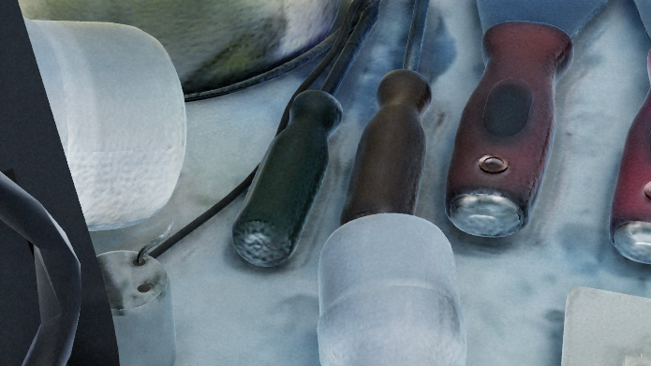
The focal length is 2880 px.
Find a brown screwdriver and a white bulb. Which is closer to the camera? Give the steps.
Brown screwdriver: pixel (399, 104), depth ~ 107.5 cm
White bulb: pixel (384, 299), depth ~ 94.4 cm
Depths: 94.4 < 107.5
Closer: white bulb
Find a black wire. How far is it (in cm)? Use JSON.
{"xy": [319, 69], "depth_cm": 111.7}
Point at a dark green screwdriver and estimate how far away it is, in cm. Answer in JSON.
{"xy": [271, 200], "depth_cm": 102.8}
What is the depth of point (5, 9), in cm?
51.5
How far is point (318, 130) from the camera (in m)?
1.068
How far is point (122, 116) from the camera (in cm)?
99.9
